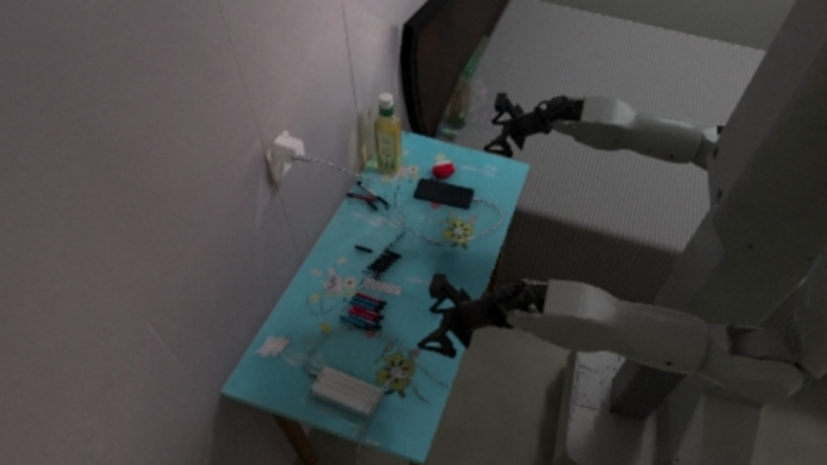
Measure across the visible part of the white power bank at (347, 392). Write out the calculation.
Real size ≈ 15.4 cm
Edges: (315, 378), (378, 405)
Size in pixels = √((378 - 315)² + (405 - 378)²) = 69 px
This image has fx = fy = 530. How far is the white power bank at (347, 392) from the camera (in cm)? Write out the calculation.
Depth = focal length × real size / size in pixels = 530 × 15.4 / 69 = 118.3 cm
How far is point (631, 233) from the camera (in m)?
1.85
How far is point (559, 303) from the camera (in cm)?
90.1
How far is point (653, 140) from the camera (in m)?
1.21
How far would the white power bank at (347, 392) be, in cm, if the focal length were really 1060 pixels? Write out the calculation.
Depth = focal length × real size / size in pixels = 1060 × 15.4 / 69 = 236.6 cm
